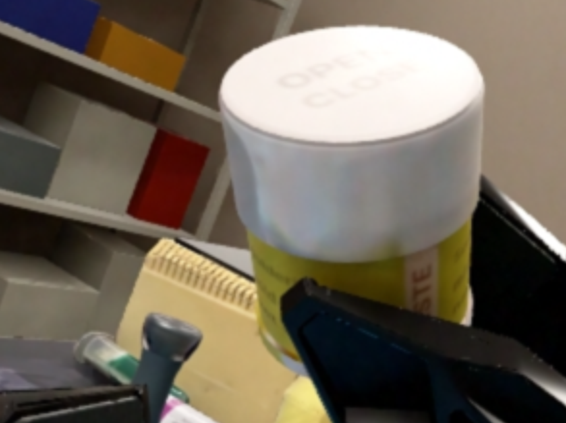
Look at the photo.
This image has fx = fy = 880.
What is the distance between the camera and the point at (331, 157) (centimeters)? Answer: 10.4
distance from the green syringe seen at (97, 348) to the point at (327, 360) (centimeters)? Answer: 44.3
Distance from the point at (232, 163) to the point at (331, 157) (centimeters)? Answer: 1.8
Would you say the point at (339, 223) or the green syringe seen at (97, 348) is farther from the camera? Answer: green syringe seen at (97, 348)
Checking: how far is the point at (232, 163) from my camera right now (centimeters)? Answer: 11.7
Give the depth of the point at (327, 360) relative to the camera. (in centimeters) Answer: 11.5
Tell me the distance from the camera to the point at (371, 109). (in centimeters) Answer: 10.8
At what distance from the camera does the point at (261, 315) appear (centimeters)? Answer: 13.3
